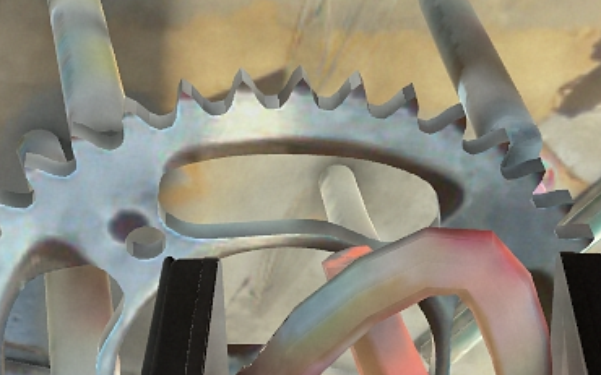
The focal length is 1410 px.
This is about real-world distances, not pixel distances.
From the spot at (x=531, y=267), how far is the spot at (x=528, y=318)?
About 21 centimetres apart.

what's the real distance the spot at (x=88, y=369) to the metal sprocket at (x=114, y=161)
Straight line: 11 centimetres.

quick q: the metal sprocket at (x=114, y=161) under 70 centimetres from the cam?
Yes

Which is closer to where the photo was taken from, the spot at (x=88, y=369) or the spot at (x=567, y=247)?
That would be the spot at (x=567, y=247).

